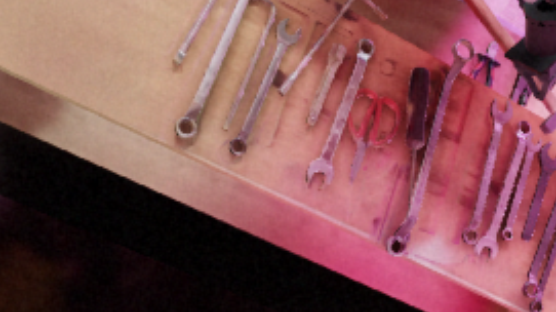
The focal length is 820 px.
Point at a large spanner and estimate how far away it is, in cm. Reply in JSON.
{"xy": [341, 115], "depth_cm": 120.0}
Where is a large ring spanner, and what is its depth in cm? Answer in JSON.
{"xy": [195, 109], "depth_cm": 111.7}
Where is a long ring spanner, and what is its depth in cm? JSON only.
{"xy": [438, 120], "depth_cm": 125.5}
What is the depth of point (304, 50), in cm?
120.2
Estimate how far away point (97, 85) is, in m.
1.088
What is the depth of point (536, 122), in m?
1.343
